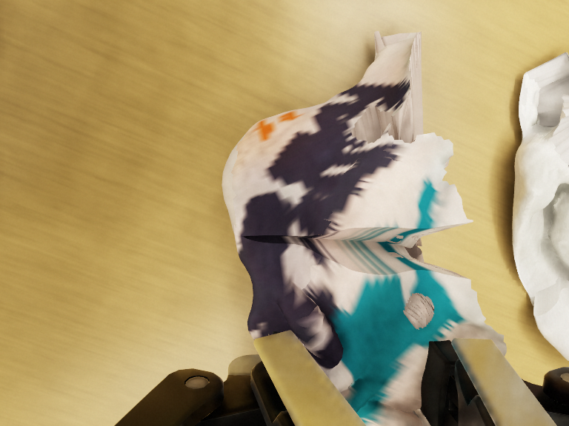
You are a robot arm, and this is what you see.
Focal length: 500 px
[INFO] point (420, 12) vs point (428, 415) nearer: point (428, 415)
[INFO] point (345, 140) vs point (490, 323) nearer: point (345, 140)
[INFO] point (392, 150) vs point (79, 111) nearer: point (392, 150)
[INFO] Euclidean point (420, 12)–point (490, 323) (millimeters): 158
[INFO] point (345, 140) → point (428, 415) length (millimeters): 88
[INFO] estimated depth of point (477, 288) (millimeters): 256
